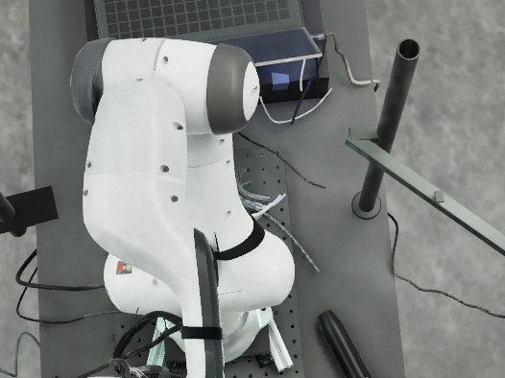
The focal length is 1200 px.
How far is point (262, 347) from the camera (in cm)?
193.7
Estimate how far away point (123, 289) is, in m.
1.58
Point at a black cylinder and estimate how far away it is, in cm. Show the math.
Position in the image: (348, 359)
Endpoints: (335, 358), (356, 347)
Span in the image = √((356 - 335)² + (358 - 347)²) = 24 px
Physical span ≈ 3.9 cm
Distance = focal length · physical span / span in the image = 1200 · 3.9 / 24 = 195.0 cm
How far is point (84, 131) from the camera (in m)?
2.08
